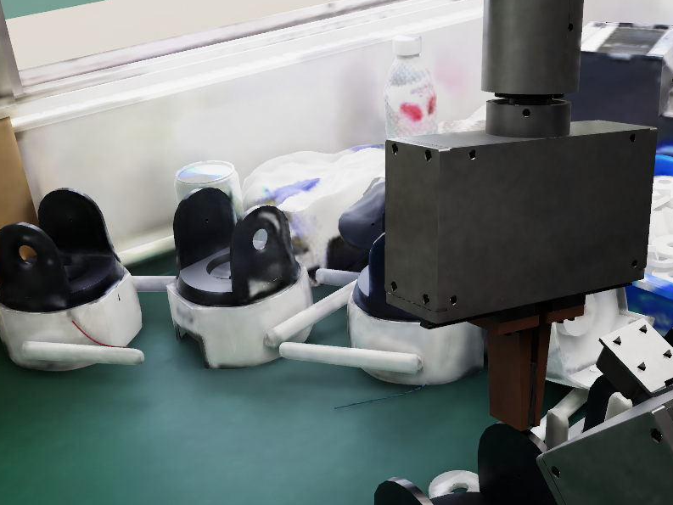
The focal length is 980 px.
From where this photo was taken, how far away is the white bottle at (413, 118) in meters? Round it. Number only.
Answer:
1.09
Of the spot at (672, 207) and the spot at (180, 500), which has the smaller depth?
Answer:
spot at (180, 500)
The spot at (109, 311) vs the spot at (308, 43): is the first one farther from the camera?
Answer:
No
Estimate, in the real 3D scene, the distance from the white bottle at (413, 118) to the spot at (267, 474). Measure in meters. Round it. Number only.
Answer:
0.50
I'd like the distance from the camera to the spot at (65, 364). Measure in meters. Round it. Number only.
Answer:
0.89
